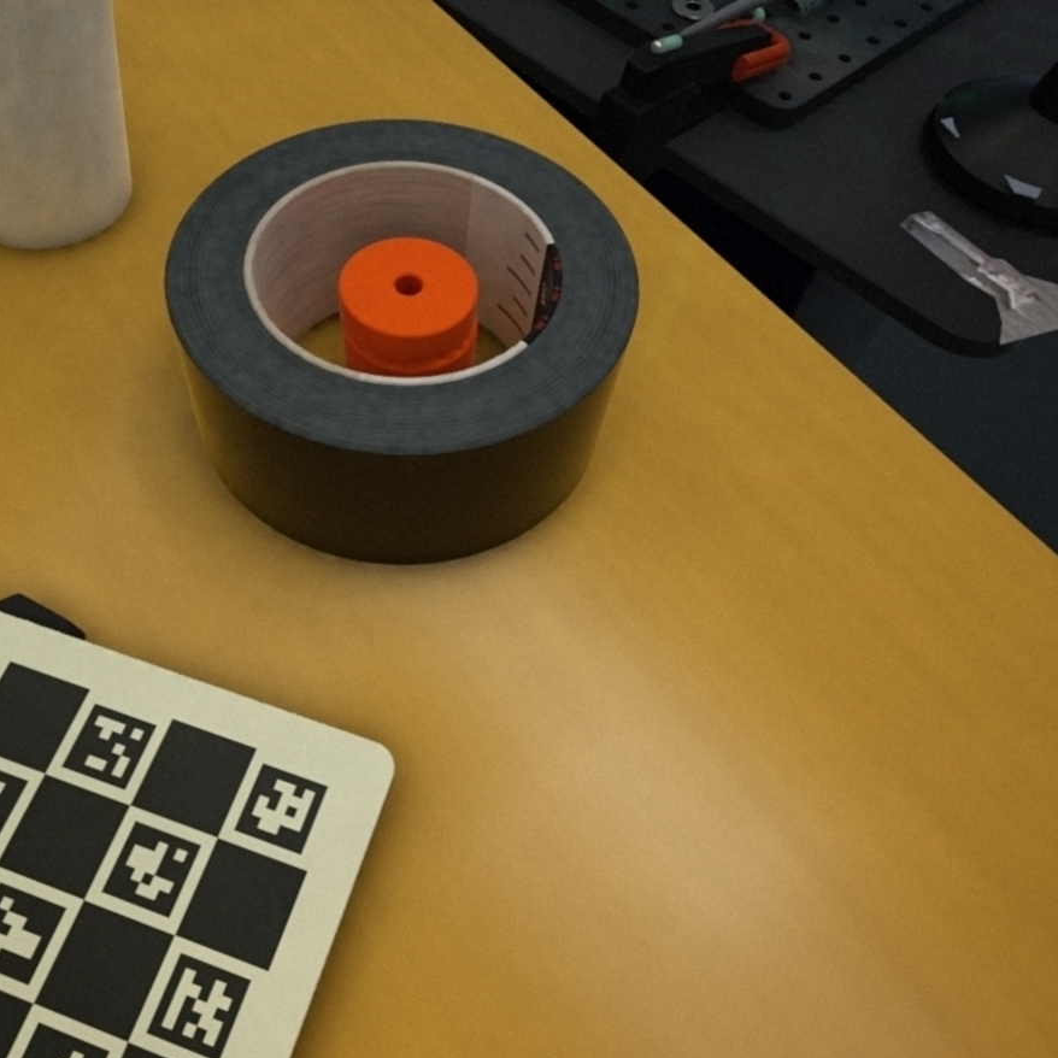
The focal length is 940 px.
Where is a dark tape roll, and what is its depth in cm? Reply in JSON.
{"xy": [336, 425], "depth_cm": 20.5}
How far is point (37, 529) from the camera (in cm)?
24.8
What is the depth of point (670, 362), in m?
0.286
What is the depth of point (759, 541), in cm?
25.4
